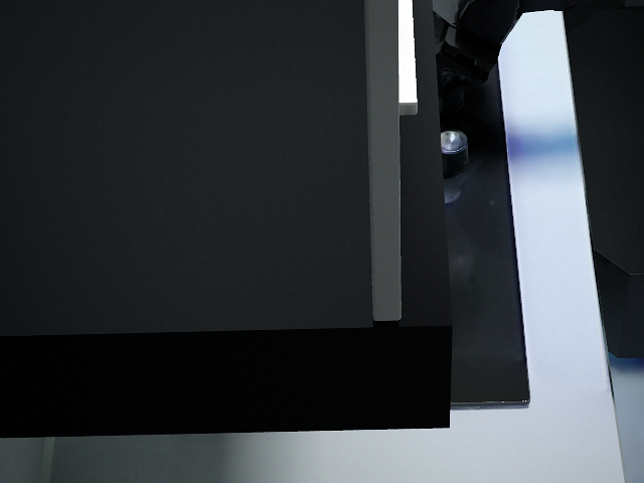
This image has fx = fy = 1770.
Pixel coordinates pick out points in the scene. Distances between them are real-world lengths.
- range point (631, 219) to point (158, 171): 1.94 m
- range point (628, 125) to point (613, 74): 0.12 m
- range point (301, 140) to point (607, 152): 2.03 m
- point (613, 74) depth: 2.98 m
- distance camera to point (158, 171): 0.91 m
